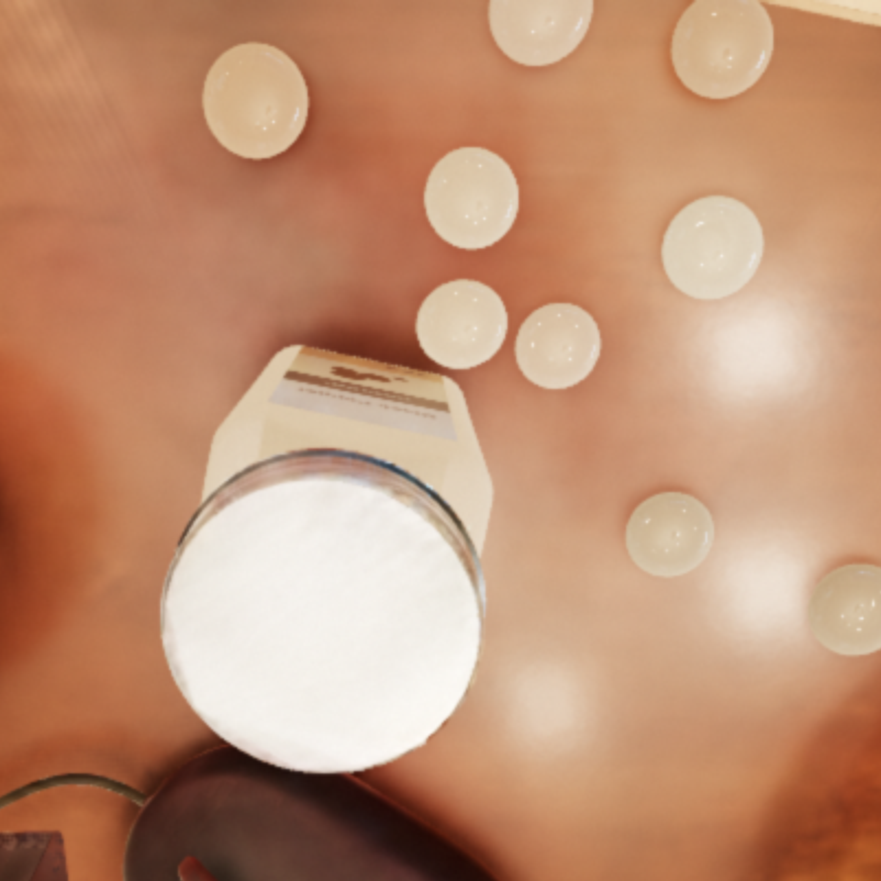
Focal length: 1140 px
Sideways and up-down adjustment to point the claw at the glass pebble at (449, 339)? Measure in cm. 0.0 cm left, 2.5 cm up.
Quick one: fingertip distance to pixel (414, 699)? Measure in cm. Approx. 5.1 cm.
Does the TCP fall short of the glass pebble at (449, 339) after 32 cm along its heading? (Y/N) N.
